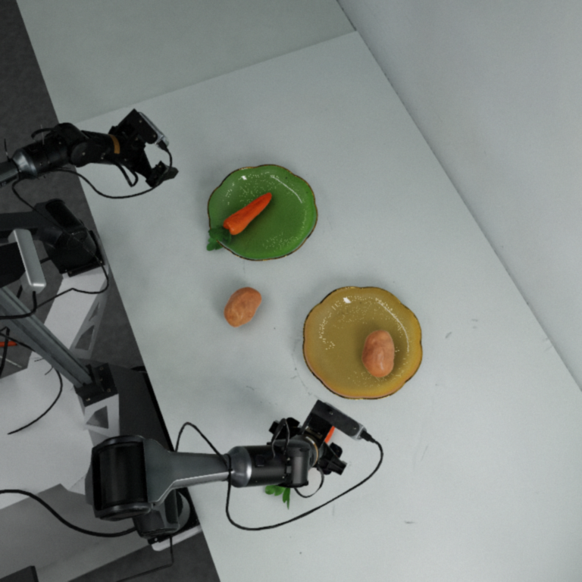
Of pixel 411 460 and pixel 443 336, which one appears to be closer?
pixel 411 460

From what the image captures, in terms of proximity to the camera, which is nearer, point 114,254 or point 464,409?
point 464,409

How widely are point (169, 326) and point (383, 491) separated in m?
0.551

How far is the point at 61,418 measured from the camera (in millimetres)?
1394

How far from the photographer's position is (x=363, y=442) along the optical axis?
127.4cm

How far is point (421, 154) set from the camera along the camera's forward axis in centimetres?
154.8

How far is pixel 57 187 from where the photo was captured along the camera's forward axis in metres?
2.391

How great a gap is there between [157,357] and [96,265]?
261 mm

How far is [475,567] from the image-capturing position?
118.4 centimetres

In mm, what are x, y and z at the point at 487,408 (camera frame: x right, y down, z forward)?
(396, 237, 1301)

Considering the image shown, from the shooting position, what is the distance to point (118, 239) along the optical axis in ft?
4.775

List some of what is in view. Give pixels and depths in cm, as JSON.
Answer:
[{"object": "orange-brown potato", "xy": [381, 342], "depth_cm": 128.6}, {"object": "green plate", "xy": [268, 227], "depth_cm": 146.3}, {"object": "orange carrot", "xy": [245, 217], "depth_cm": 143.9}]

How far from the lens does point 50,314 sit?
56.57 inches

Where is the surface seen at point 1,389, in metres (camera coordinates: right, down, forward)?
(-0.635, 0.217, 1.419)

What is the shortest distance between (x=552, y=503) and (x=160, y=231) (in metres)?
0.986

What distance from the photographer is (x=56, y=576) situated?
174.8 centimetres

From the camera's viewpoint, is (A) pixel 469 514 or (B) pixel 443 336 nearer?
(A) pixel 469 514

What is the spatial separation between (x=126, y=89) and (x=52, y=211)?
1.620 feet
